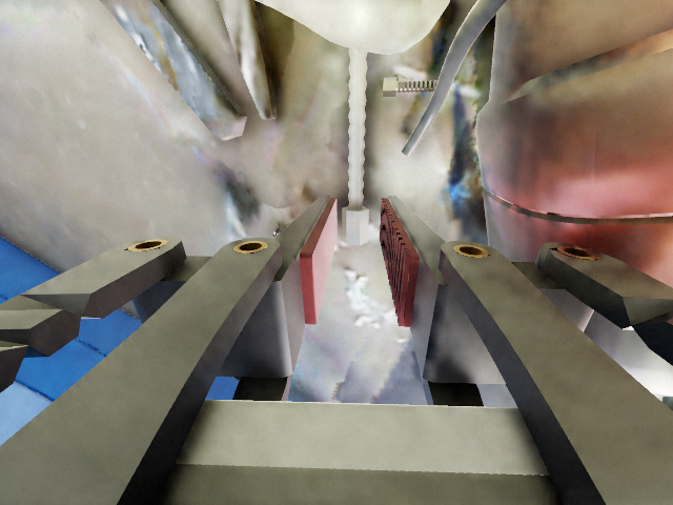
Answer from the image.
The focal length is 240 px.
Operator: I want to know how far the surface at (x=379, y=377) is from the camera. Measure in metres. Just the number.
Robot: 0.178
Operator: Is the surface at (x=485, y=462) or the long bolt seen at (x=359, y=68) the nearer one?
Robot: surface at (x=485, y=462)
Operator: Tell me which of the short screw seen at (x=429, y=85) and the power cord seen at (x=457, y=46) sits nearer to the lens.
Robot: power cord
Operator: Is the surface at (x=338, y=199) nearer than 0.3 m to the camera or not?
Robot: Yes.
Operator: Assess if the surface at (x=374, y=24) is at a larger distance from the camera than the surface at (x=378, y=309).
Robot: No.
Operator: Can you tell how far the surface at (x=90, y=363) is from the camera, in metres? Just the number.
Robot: 0.179
